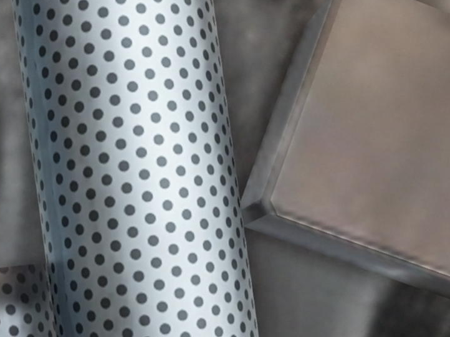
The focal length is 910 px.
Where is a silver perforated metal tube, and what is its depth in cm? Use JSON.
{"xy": [163, 85], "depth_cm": 21.0}
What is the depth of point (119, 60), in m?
0.208
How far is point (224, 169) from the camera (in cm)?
22.0
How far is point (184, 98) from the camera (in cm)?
21.2
